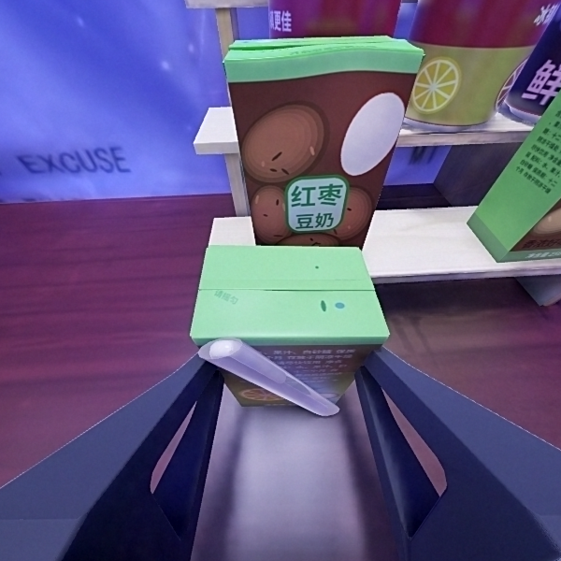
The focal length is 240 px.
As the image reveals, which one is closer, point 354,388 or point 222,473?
point 222,473

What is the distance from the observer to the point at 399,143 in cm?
15.2

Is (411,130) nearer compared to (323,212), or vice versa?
(323,212)

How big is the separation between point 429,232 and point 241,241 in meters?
0.140

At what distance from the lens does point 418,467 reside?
0.079m

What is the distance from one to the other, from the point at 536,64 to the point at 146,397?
0.268m

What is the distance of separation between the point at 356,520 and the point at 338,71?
20.1cm

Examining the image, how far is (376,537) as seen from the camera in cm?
12.3

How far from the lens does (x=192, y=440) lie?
88 millimetres

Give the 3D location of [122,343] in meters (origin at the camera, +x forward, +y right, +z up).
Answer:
(0.189, -0.124, -0.048)

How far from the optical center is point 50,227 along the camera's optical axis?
0.279 metres

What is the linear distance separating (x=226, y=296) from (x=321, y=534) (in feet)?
0.439

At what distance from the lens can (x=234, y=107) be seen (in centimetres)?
7.9

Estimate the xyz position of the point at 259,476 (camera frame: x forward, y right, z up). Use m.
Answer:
(0.138, -0.012, -0.109)

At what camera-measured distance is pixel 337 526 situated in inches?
4.95

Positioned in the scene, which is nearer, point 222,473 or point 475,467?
point 475,467

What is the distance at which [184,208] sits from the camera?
0.973 feet
